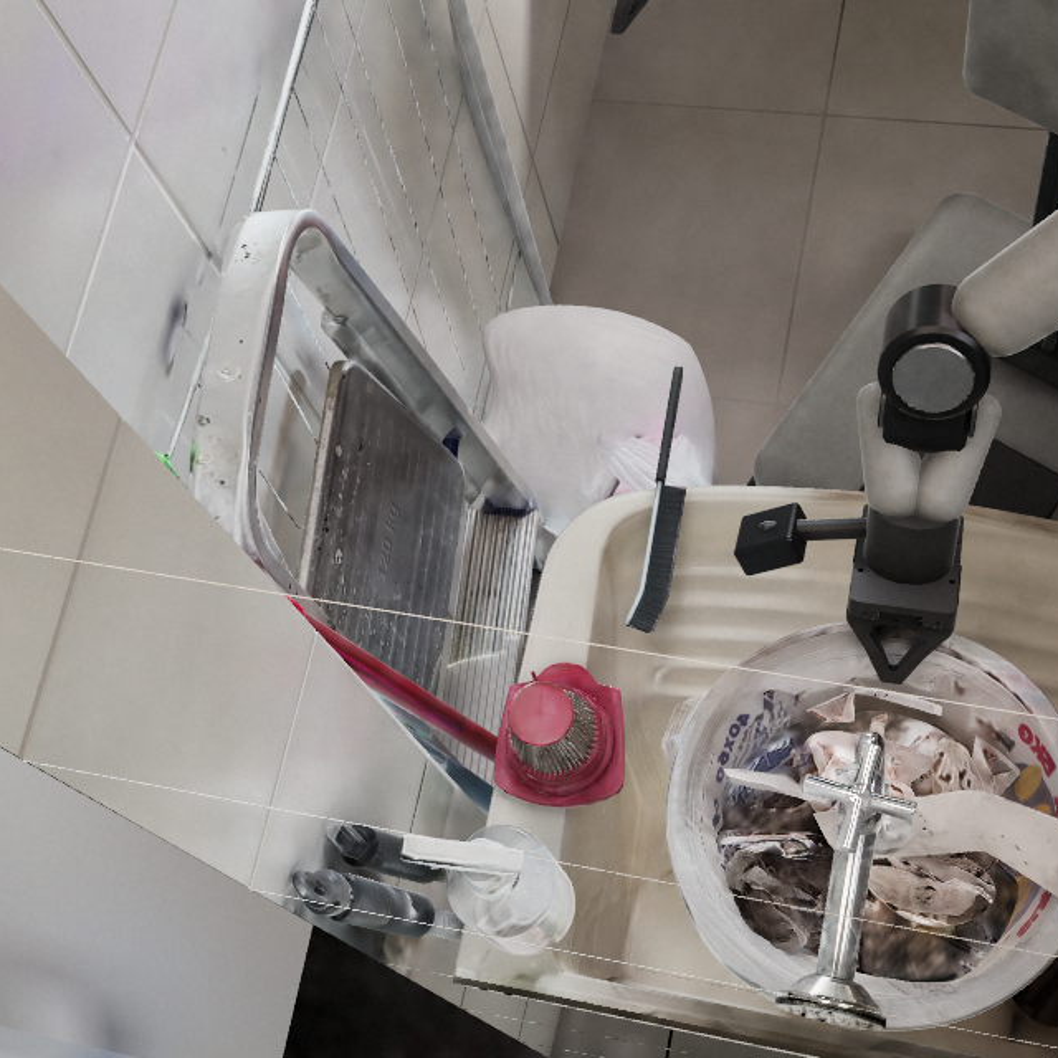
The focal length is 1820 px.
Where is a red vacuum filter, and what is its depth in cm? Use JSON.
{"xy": [559, 708], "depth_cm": 132.3}
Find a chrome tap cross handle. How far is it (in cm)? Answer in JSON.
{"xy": [862, 804], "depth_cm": 99.7}
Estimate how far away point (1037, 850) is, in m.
1.140
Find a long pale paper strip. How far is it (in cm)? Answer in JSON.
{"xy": [1032, 852], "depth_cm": 114.1}
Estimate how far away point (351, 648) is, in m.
1.300
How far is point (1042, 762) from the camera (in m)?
1.177
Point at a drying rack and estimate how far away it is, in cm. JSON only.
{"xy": [467, 63], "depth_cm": 199.5}
